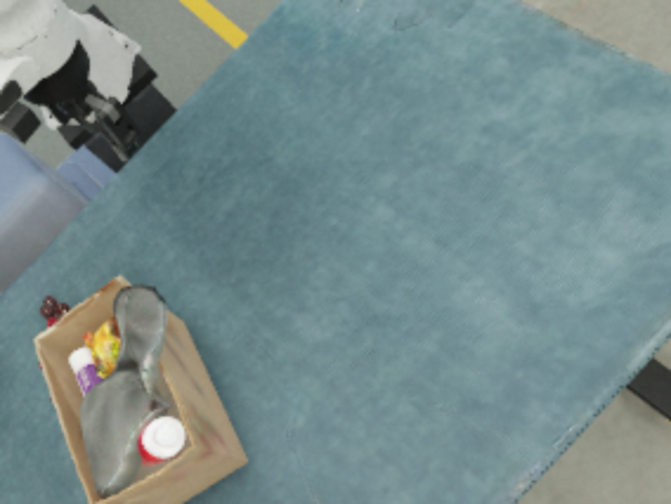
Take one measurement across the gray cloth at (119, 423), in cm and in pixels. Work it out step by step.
True span ≈ 21.8 cm
Edges: (97, 494), (160, 295)
Span in pixels = sqrt((160 - 97)^2 + (494 - 295)^2) = 209 px
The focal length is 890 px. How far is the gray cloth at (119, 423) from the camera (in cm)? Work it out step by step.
Distance from the camera = focal length * true span / span in pixels = 890 * 21.8 / 209 = 92.8 cm
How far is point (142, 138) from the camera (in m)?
1.40
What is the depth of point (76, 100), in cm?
83.2
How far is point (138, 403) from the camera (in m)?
0.94
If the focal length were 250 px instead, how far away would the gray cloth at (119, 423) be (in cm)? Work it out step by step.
Distance from the camera = focal length * true span / span in pixels = 250 * 21.8 / 209 = 26.1 cm
